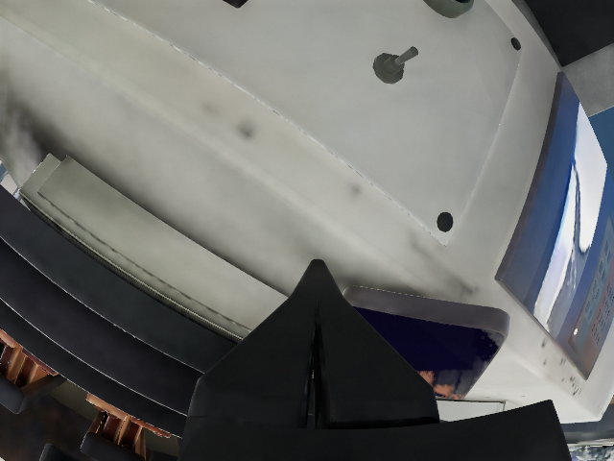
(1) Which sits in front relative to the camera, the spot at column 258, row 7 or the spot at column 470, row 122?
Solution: The spot at column 258, row 7
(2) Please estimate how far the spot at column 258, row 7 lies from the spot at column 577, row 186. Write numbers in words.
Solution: Twenty centimetres
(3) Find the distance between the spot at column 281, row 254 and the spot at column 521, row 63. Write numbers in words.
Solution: Sixteen centimetres
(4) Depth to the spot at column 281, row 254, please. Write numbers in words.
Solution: Twelve centimetres
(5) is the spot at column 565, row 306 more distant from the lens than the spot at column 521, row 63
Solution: Yep
